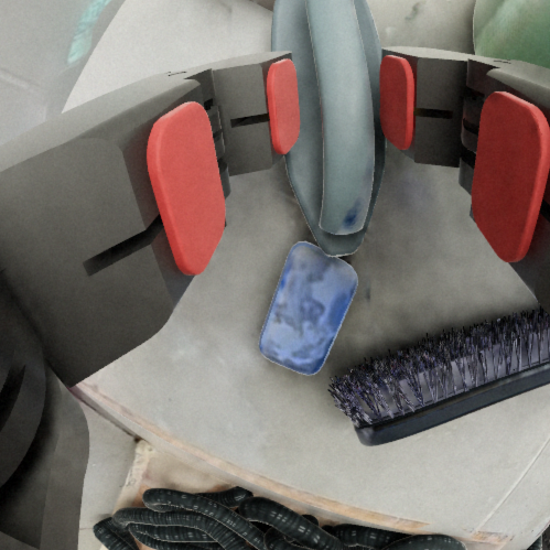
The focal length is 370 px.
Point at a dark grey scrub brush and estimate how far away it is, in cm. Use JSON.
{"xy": [530, 362], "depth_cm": 17.9}
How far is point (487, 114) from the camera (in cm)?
7.3
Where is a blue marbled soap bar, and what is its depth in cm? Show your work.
Position in the image: (311, 301)
Edge pixels: (273, 294), (341, 324)
Span in the image = √((341 − 273)² + (324 − 294)²) = 74 px
True span ≈ 4.2 cm
Distance = focal length × true span ÷ span in the image = 370 × 4.2 ÷ 74 = 21.0 cm
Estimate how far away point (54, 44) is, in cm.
17.6
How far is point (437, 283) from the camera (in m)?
0.23
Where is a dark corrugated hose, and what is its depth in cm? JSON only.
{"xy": [116, 543], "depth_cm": 25.9}
